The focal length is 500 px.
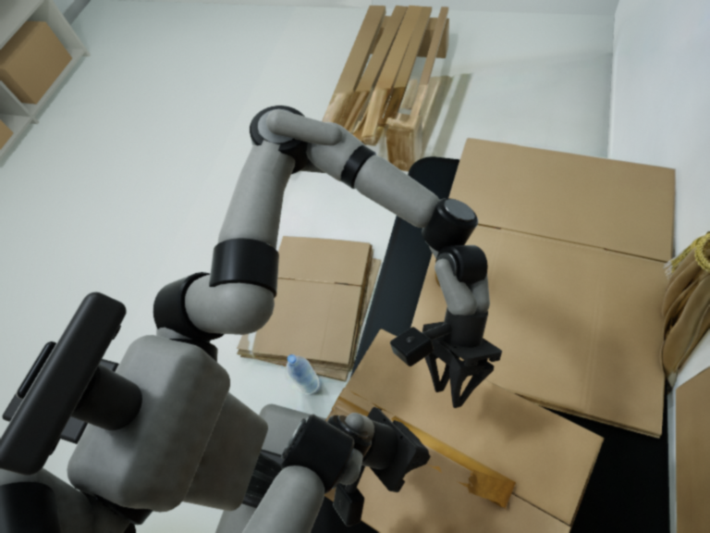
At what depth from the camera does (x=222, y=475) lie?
80.3 cm

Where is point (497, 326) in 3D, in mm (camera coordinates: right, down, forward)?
(331, 138, 1151)

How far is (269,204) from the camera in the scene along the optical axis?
67.7cm

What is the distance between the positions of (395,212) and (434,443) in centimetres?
39.1

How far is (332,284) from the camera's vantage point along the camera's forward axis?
79.64 inches

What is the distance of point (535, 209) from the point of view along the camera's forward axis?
4.230 feet

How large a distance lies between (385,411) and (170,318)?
0.401 metres

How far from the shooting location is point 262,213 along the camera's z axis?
664 mm

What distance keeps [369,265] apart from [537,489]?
1369 millimetres

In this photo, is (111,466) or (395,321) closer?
(111,466)

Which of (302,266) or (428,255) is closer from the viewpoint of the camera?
(428,255)

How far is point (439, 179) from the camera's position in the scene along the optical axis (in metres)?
1.415

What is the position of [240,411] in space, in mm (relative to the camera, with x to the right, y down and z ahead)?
(-190, 241, 828)

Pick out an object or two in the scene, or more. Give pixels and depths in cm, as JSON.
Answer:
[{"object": "blue water bottle", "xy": [304, 384], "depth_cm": 177.6}, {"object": "brown tape strip", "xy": [495, 492], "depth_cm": 73.8}]

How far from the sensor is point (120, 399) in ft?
1.831

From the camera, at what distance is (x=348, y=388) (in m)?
0.890

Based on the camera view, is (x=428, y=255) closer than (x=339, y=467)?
No

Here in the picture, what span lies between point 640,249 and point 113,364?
1.154m
